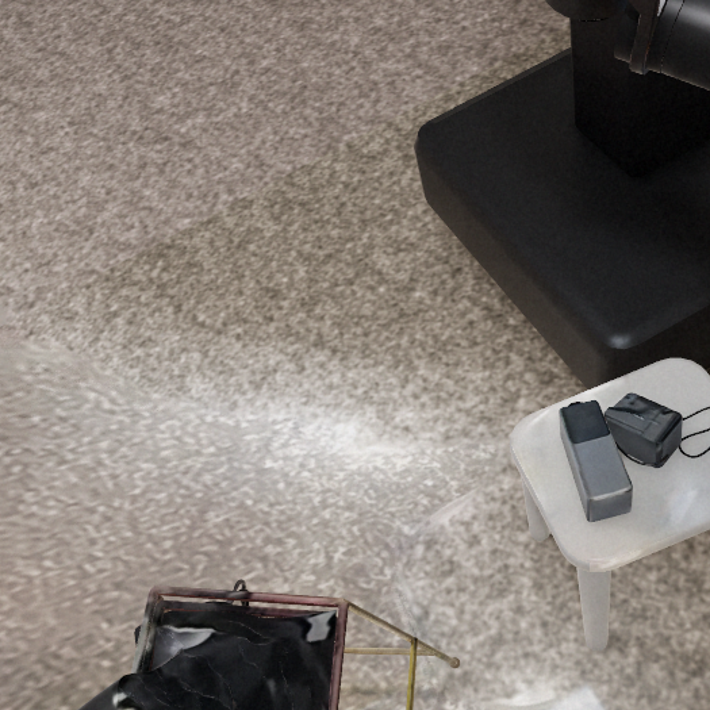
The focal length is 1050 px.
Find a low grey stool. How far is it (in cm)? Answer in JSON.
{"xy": [698, 492], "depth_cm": 123.2}
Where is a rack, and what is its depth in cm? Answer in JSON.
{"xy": [161, 607], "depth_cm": 121.7}
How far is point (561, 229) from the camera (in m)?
1.543
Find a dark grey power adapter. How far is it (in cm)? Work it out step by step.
Location: (588, 423)
Edge pixels: (578, 403), (613, 516)
Size in pixels = sqrt((613 - 578)**2 + (516 - 403)**2) = 118 px
Actual size ~ 13.9 cm
Depth = focal length * actual size / size in pixels = 1050 * 13.9 / 118 = 123.7 cm
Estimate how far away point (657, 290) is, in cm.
144.4
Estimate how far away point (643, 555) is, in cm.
122.0
